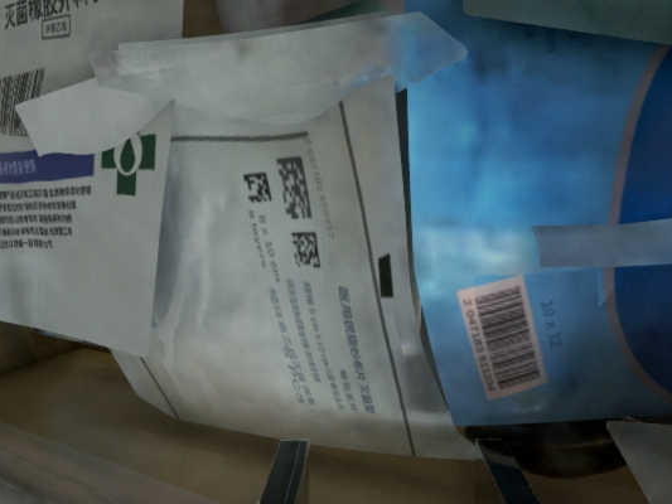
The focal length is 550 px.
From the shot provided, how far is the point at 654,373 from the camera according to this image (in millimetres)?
120

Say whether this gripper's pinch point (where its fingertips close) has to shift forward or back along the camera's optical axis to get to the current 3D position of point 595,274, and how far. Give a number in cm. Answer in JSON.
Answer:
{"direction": "back", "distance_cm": 2.7}

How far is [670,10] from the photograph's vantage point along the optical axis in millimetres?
85

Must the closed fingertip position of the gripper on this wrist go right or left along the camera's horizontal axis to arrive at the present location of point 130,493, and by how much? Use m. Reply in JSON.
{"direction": "left", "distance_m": 0.079}

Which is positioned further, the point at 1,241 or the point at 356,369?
the point at 1,241

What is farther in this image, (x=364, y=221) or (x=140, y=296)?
(x=140, y=296)

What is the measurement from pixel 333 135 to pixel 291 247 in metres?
0.032

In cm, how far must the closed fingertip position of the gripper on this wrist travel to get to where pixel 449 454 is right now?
2.1

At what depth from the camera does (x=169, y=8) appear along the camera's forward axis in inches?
6.01

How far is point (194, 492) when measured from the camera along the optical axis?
172 mm

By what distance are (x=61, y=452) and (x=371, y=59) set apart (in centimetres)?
18.3

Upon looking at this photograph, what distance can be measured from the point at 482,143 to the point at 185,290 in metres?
0.101

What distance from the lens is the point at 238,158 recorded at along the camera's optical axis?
14.8 cm

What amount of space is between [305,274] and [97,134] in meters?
0.080

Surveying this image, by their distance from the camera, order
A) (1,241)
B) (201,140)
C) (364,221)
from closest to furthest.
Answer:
(364,221) → (201,140) → (1,241)

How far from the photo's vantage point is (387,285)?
131mm

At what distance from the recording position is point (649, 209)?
0.108 metres

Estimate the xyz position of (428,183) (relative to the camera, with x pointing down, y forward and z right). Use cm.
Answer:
(-1.5, 11.9, 2.0)

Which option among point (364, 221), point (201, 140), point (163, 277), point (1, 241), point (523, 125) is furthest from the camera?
point (1, 241)

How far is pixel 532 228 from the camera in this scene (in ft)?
0.375

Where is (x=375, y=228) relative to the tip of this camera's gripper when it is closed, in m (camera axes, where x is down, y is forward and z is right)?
(-0.063, -0.011, -0.005)

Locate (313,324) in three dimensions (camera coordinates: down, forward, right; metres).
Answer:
(0.019, 0.147, -0.006)

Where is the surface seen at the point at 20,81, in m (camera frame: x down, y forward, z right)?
(-0.059, 0.196, -0.109)

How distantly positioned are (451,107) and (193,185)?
0.256 ft

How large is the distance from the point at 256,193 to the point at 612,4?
9.3 centimetres

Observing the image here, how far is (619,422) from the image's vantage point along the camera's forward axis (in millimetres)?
125
